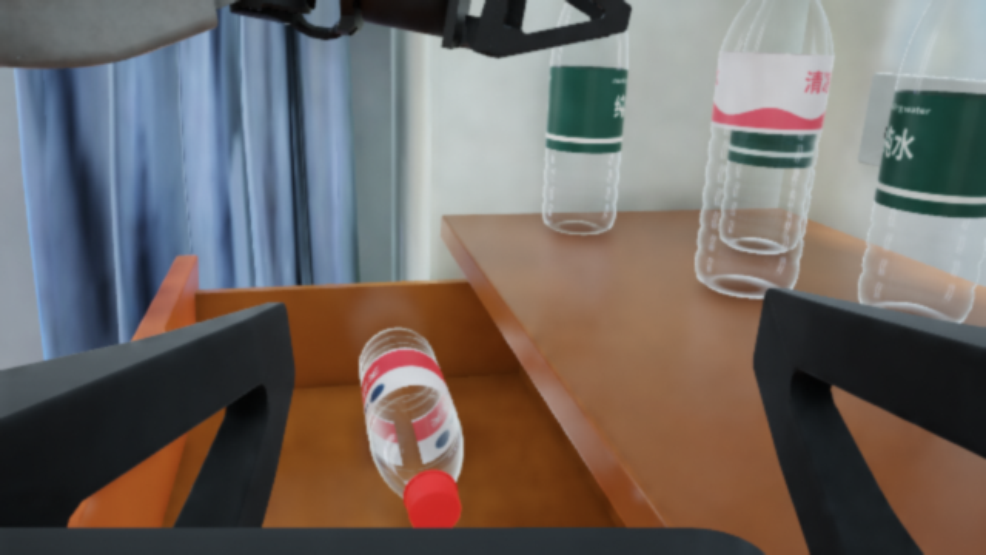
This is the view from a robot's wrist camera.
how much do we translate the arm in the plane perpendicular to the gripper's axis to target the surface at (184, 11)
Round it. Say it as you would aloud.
Left by seventeen centimetres, then up by zero centimetres

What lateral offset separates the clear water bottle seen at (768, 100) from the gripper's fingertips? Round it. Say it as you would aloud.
Right by sixteen centimetres

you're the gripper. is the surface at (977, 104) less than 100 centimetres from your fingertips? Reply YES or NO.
YES

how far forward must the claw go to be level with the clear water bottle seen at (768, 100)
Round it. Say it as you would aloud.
Thirty-four centimetres

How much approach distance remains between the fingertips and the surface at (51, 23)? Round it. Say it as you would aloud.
Thirty-one centimetres

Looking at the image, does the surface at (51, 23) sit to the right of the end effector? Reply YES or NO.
NO

